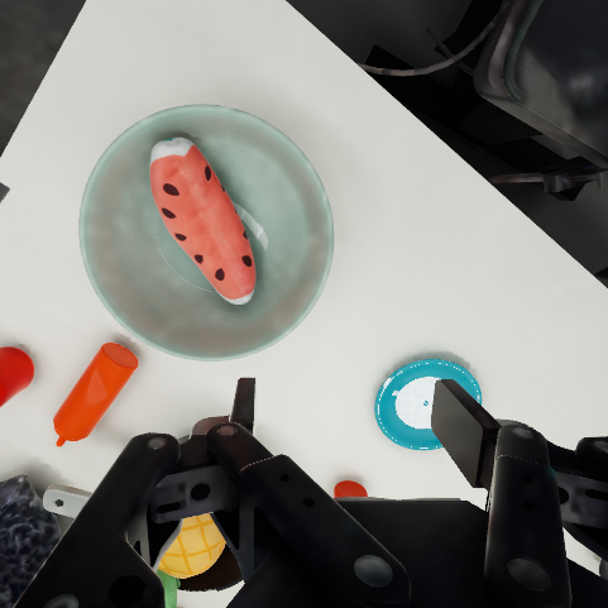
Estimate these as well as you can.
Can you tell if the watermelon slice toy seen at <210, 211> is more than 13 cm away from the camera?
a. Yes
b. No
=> a
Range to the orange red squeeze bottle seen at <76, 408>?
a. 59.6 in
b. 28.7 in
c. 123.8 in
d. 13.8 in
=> d
